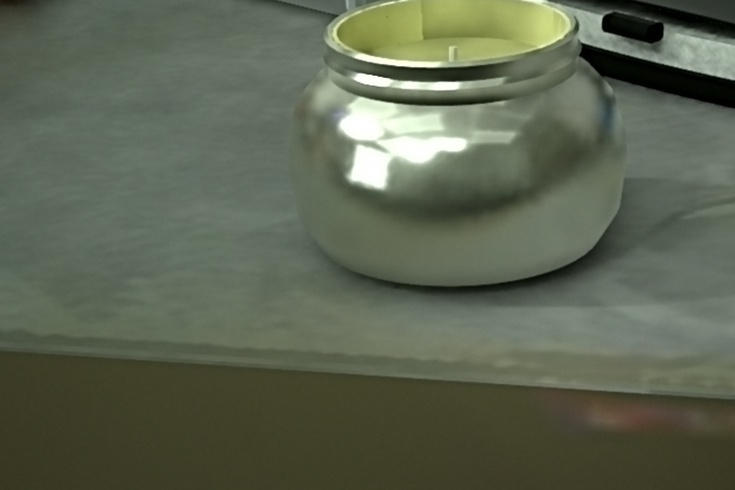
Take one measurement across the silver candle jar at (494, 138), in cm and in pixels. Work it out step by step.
Physical span ≈ 8.4 cm
Endpoints: (288, 138), (625, 138)
Span in pixels = 625 - 288 = 337 px
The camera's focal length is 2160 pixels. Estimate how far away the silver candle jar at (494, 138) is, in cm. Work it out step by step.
Depth = focal length · physical span / span in pixels = 2160 · 8.4 / 337 = 53.8 cm
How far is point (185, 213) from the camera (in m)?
0.598
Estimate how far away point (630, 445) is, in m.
0.487
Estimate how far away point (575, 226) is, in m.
0.530
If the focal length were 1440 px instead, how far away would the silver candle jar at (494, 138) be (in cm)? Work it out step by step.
Depth = focal length · physical span / span in pixels = 1440 · 8.4 / 337 = 35.9 cm
